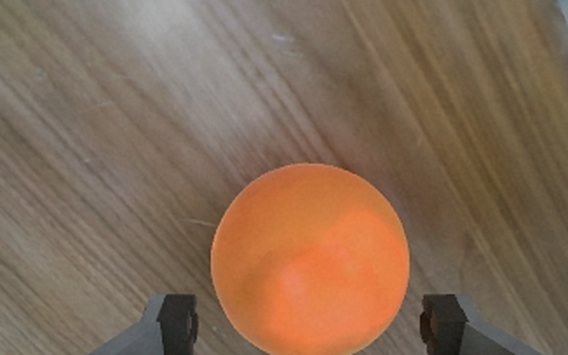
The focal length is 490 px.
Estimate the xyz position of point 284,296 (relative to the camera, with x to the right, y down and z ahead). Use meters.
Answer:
(0.000, 0.039, 0.157)

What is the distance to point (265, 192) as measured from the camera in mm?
173

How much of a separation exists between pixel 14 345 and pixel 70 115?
0.138 metres

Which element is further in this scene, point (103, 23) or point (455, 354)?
point (103, 23)

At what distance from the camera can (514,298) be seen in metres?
0.247

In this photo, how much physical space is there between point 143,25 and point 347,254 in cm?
12.2

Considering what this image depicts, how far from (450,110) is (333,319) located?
106 millimetres

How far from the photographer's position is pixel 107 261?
241 mm

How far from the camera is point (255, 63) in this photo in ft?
0.669

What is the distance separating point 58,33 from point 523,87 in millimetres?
192

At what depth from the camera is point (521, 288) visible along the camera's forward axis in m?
0.245

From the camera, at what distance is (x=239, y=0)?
19.5 centimetres

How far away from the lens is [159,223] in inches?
9.16

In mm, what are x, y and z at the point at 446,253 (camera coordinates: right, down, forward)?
(79, 37, 238)

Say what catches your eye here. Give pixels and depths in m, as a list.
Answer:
- orange ball [305, 260]: 0.156 m

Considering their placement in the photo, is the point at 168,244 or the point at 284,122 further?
the point at 168,244

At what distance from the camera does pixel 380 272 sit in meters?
0.163
